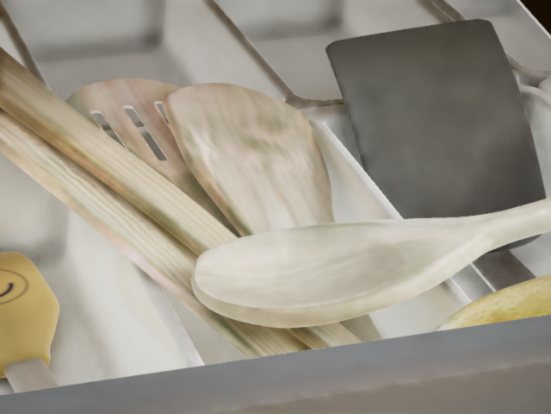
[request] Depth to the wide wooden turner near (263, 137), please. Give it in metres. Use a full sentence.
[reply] The distance from the camera to the wide wooden turner near (263, 137) is 0.70 m.
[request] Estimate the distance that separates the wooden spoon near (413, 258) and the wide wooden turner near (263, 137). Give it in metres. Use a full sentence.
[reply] In the real scene, the wooden spoon near (413, 258) and the wide wooden turner near (263, 137) are separated by 0.12 m, point to point.
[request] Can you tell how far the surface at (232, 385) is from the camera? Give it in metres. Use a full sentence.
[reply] Along the camera's viewing axis, the surface at (232, 385) is 0.41 m out.
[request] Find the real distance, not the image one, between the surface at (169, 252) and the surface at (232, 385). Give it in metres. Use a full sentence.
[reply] Taking depth into account, the surface at (169, 252) and the surface at (232, 385) are 0.21 m apart.
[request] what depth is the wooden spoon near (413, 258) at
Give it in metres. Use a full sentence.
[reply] The wooden spoon near (413, 258) sits 0.59 m from the camera.
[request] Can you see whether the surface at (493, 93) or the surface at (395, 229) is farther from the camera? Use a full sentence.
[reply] Of the surface at (493, 93) and the surface at (395, 229), the one sitting further away is the surface at (493, 93).
